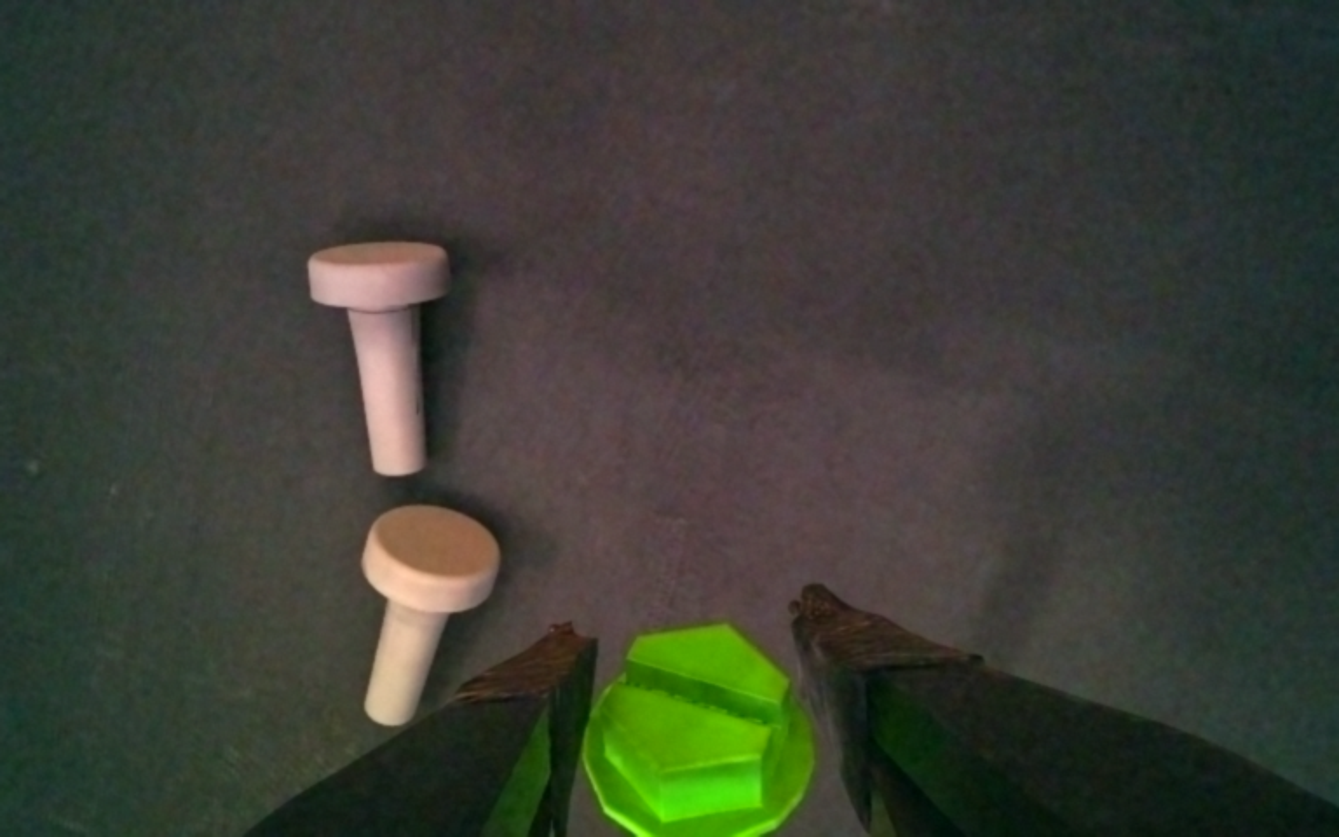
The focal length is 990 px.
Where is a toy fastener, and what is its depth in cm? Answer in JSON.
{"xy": [342, 278], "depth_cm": 22.5}
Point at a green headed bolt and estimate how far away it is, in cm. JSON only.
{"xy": [713, 700], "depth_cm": 14.3}
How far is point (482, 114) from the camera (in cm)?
24.9
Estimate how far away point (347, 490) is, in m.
0.269
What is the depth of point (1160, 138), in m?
0.222
